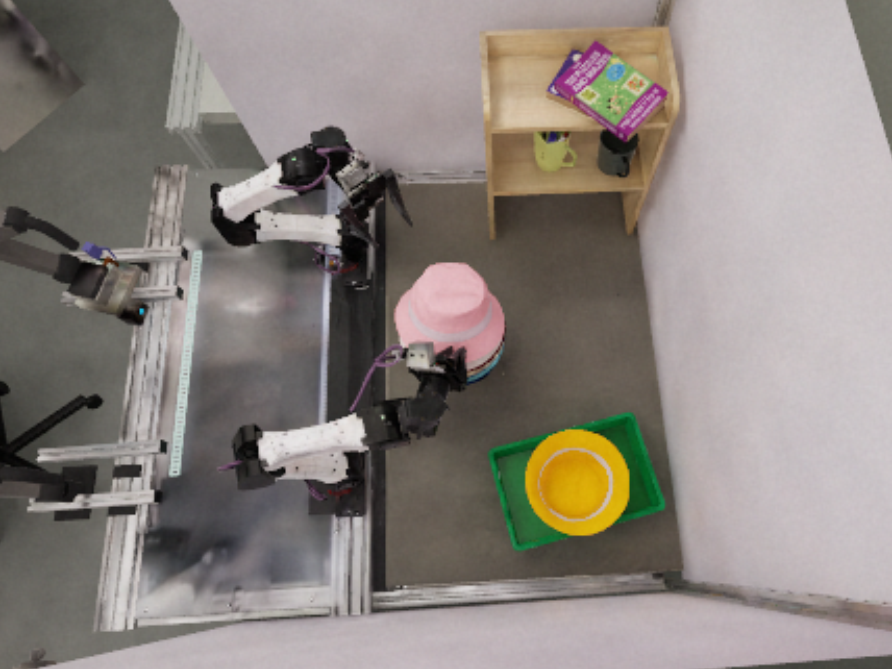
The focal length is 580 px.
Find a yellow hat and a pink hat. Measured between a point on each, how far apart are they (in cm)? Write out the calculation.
Yellow hat: at (570, 480), depth ~ 143.3 cm
Pink hat: at (451, 301), depth ~ 115.7 cm
Difference in the image plane ~ 47.9 cm
Depth difference = 143.3 - 115.7 = 27.6 cm
Straight-line distance = sqrt(difference in the image plane**2 + depth difference**2) = sqrt(47.9**2 + 27.6**2) = 55.3 cm
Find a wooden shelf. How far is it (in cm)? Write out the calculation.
Pixel: (507, 105)
Edges: (483, 134), (672, 128)
Span in pixels = sqrt((672 - 483)**2 + (134 - 128)**2) = 189 px
True span ~ 40.6 cm
Distance from the camera = focal length * true span / span in pixels = 580 * 40.6 / 189 = 124.6 cm
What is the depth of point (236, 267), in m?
1.568
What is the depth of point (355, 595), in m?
1.345
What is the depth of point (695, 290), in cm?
123.8
